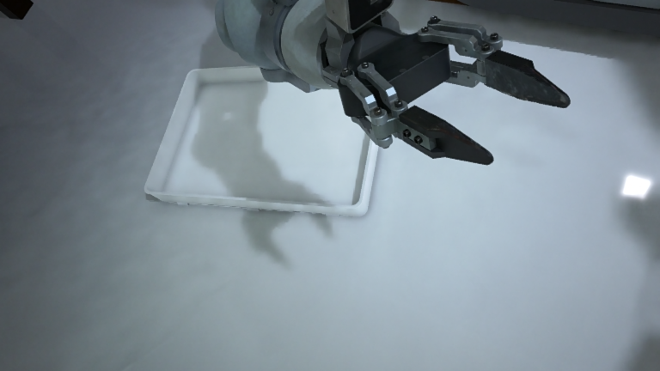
<question>Give me the depth of the point at (283, 28).
A: 0.558 metres
B: 0.282 metres
C: 0.397 metres
D: 0.201 metres</question>
<answer>C</answer>
<question>Judge whether the point at (430, 60) lies more than 0.2 metres away from the camera.
A: No
B: Yes</question>
<answer>B</answer>
<question>The point at (408, 88) closer than the point at (254, 179)?
A: Yes
B: No</question>
<answer>A</answer>
<question>What is the distance between the camera and the point at (313, 139)?
A: 0.854 metres
B: 0.100 metres
C: 0.204 metres
D: 0.417 metres</question>
<answer>A</answer>
